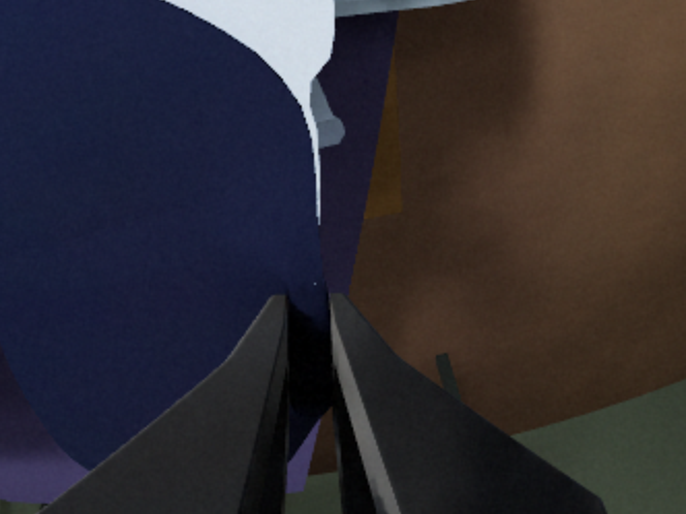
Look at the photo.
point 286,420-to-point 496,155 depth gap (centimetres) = 117.9
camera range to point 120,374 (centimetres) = 16.2
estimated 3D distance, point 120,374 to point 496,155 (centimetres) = 123.1
